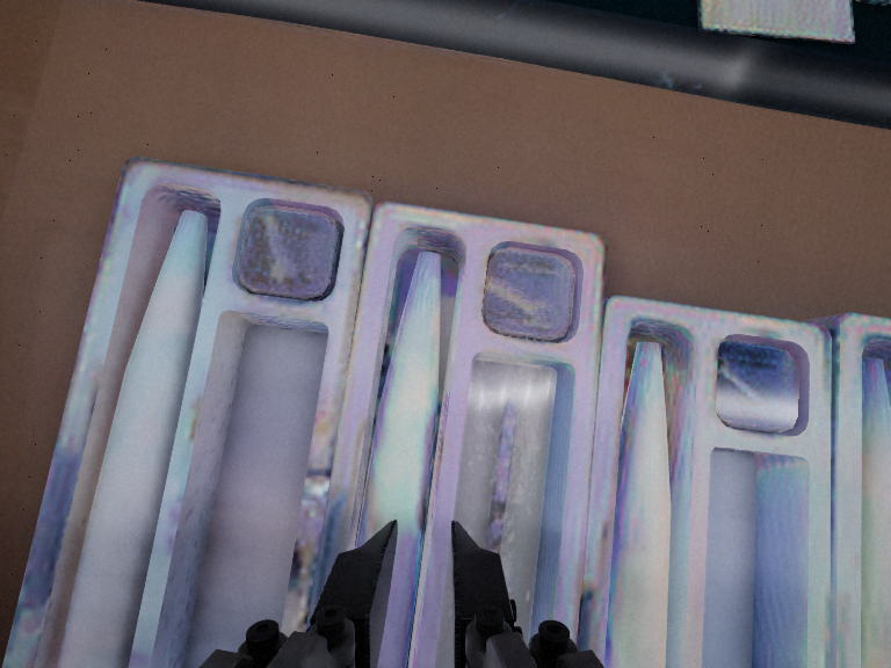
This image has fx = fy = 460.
Input: Before the grasp: does the rounded square block near (743, 391) fit within a 6.3 cm grip aperture? Reply YES or NO.
Output: YES
